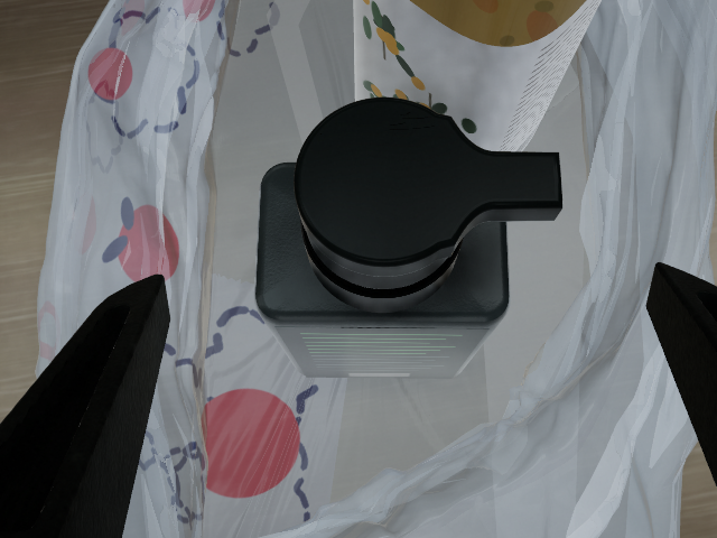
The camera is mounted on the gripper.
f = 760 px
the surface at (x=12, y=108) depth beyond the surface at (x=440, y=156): 15.3 cm
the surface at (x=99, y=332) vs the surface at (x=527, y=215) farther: the surface at (x=527, y=215)
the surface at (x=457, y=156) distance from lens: 14.4 cm
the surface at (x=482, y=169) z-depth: 14.4 cm
